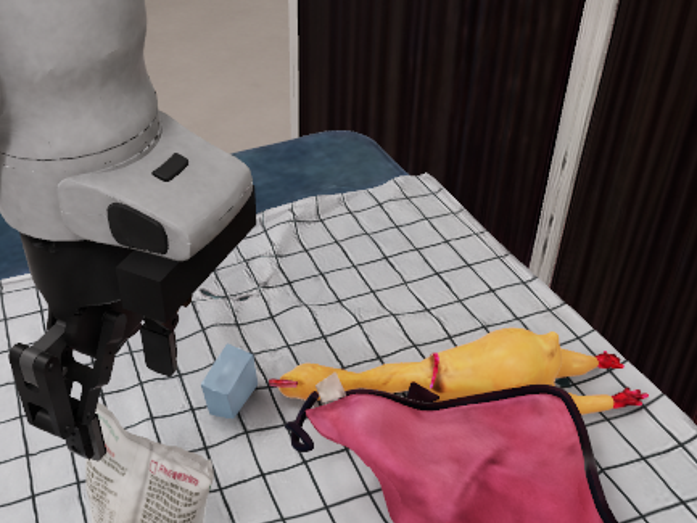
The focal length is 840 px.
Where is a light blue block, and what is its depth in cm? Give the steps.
Pixel: (221, 395)
Opposite edges: (209, 413), (249, 352)
Span in pixels = √((249 - 209)² + (413 - 352)²) = 73 px
Physical span ≈ 6.9 cm
Distance = focal length × physical span / span in pixels = 840 × 6.9 / 73 = 79.4 cm
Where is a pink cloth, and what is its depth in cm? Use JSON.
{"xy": [517, 483], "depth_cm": 67.3}
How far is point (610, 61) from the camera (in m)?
1.188
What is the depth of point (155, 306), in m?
0.396
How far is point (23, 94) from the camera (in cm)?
36.4
